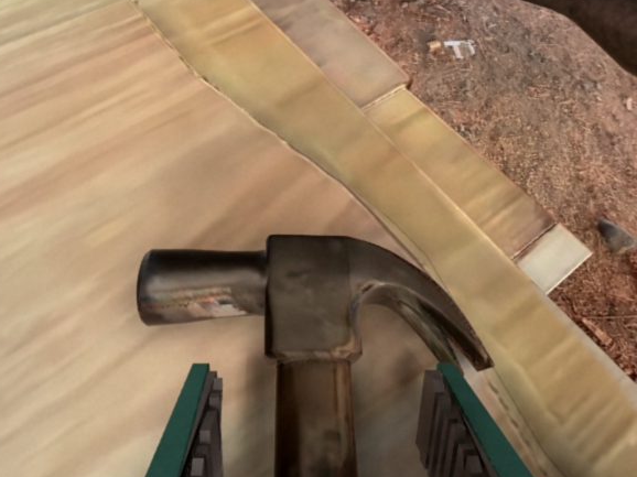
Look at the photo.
Are my finger tips less than 10 inches off from the point at <298, 93>?
Yes

Give me the in-plane correction for aiming the gripper at the wooden handled chisel. Report lengths in inches. Reply in plain English.
4.1 inches to the right and 3.7 inches up, roughly.

After a 4.8 inches push forward along its pointing axis, is the end effector still shy of the point at <412, 324>?
No

